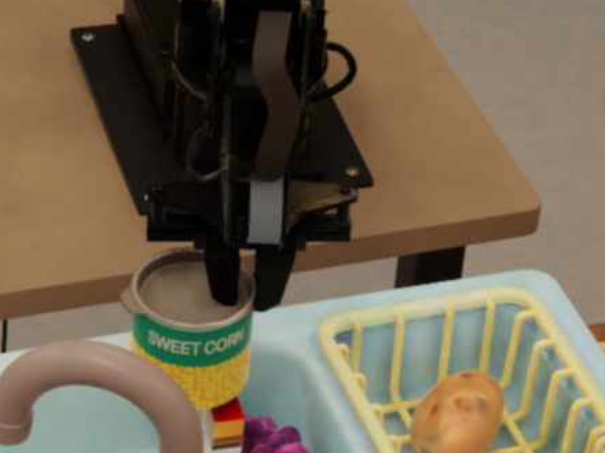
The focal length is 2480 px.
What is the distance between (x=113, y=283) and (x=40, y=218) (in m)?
0.073

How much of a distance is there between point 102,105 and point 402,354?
1.250 feet

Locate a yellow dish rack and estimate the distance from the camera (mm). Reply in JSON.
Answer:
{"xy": [442, 305], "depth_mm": 1345}

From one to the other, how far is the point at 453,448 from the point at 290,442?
0.085 meters

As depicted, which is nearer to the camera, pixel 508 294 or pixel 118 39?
pixel 508 294

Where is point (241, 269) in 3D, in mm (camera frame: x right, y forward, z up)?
(-31, 1236, -22)

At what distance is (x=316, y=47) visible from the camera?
1542 mm

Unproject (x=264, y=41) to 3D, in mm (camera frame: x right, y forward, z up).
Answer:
(-17, 1108, 83)

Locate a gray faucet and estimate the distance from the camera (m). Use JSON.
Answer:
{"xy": [103, 365], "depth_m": 1.019}

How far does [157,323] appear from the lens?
1205 mm

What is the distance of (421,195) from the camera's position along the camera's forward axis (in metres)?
1.612

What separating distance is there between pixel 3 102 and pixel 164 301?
1.557 ft

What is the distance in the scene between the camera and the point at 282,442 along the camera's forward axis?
128.9cm

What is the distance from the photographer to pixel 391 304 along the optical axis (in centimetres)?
135.3

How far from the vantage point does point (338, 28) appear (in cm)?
176.5

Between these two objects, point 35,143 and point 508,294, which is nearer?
point 508,294

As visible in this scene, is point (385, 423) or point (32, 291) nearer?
point (385, 423)

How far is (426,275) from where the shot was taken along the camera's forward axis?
169.9 centimetres

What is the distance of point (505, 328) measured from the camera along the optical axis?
1.368 metres
